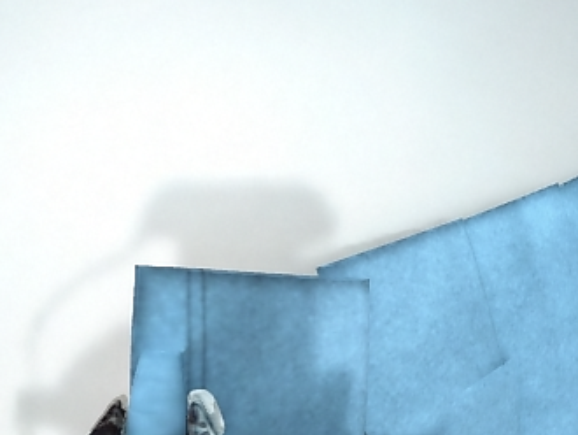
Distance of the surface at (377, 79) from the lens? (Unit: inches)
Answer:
The depth is 9.1 in.
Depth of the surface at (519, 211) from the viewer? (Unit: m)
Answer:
Around 0.217 m.
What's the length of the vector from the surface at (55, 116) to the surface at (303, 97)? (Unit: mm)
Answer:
Just about 123 mm.
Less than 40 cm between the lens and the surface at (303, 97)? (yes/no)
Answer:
Yes.
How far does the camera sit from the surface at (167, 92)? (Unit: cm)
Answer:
Estimated at 21.3 cm.
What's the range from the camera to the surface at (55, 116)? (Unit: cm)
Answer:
20.2 cm from the camera.
